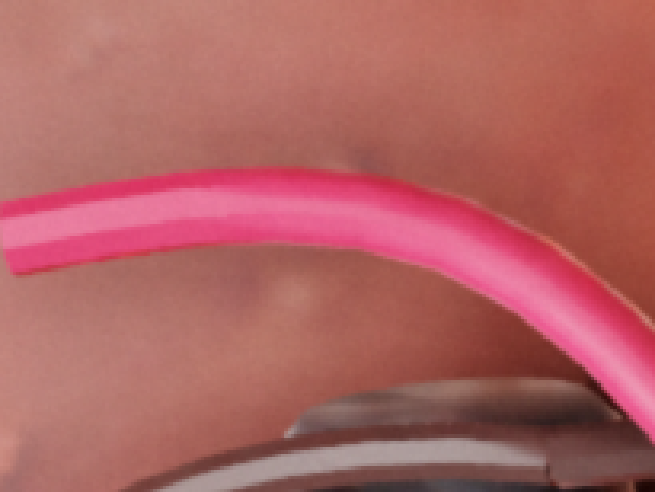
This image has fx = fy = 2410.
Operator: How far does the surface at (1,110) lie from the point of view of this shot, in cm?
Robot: 12.2 centimetres from the camera.
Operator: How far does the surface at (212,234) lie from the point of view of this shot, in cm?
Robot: 9.7 centimetres from the camera.
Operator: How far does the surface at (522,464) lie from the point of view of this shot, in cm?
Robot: 9.9 centimetres from the camera.
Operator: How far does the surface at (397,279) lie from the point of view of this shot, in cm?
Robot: 12.2 centimetres from the camera.
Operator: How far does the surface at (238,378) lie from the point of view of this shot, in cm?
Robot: 12.2 centimetres from the camera.
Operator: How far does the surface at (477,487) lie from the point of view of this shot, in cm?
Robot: 10.6 centimetres from the camera.
